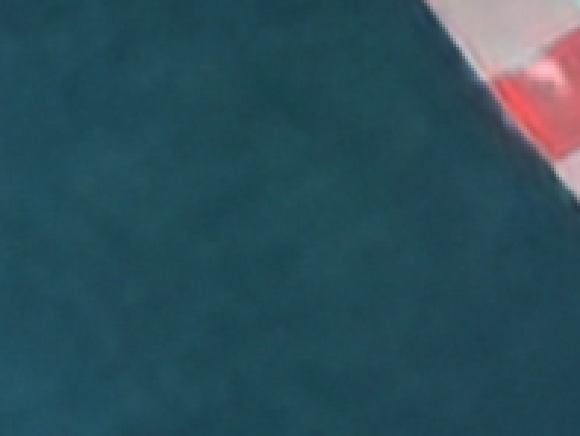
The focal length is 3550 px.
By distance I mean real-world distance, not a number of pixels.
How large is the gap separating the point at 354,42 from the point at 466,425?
0.148 metres

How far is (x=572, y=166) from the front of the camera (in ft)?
3.633

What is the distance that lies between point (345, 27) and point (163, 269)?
10.4 centimetres

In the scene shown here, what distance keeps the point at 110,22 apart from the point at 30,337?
0.120 metres

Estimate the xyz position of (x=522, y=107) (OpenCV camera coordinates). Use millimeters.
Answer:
(74, -35, 1122)

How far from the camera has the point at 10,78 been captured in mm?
1160

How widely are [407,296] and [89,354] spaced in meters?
0.100

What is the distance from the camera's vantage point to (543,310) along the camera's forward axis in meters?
1.082

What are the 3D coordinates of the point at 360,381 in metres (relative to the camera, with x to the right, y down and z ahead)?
(0.021, 0.050, 1.078)

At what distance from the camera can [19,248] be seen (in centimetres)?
112.3

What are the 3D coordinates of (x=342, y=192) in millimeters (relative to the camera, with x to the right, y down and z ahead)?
(17, -8, 1116)

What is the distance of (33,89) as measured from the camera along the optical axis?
3.791ft

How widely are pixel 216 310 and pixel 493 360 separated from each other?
89mm

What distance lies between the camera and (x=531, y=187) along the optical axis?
110.6 centimetres

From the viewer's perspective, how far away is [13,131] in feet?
3.766

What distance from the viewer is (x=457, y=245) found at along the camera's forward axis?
109.9 cm

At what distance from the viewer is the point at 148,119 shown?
114.2cm
